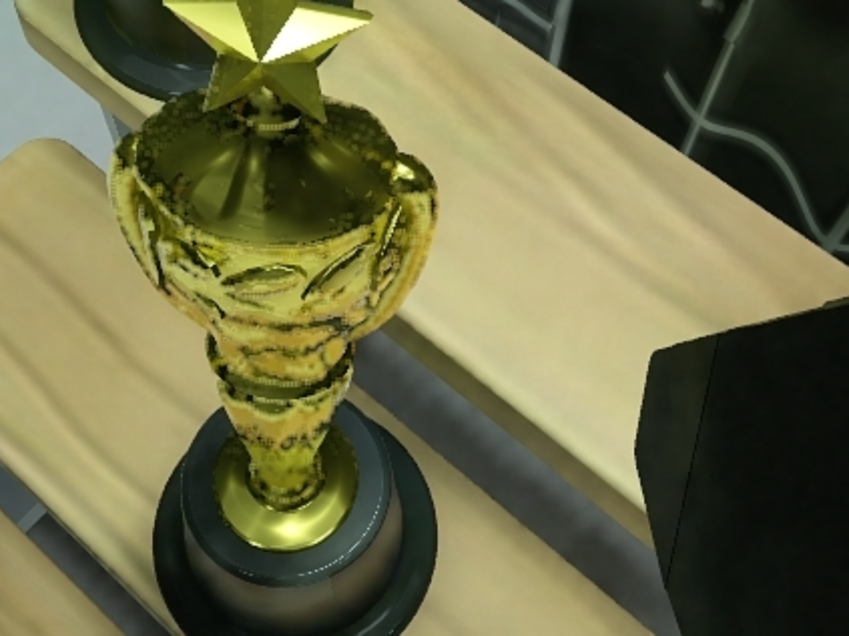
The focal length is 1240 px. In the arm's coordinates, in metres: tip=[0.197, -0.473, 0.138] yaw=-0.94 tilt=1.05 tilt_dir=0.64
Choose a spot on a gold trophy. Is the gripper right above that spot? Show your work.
Gold trophy: pixel (288, 490)
Going straight down, the gripper lands at: (324, 589)
Offset right in the image ≈ -0.005 m
Offset up in the image ≈ 0.011 m
Image right, in the arm's axes = (cos(yaw), sin(yaw)) = (cos(-0.94), sin(-0.94)) = (0.590, -0.808)
Image up, in the arm's axes = (-sin(yaw), cos(yaw)) = (0.808, 0.590)
Move = offset right × image right + offset up × image up = -0.005 × (0.590, -0.808) + 0.011 × (0.808, 0.590) = (0.006, 0.011) m
Goal = tip + move = (0.197, -0.473) + (0.006, 0.011) = (0.203, -0.462) m
Length of the move = √(0.006² + 0.011²) = 0.013 m
Lined up (within 0.02 m)? 0.013 < 0.02, so yes
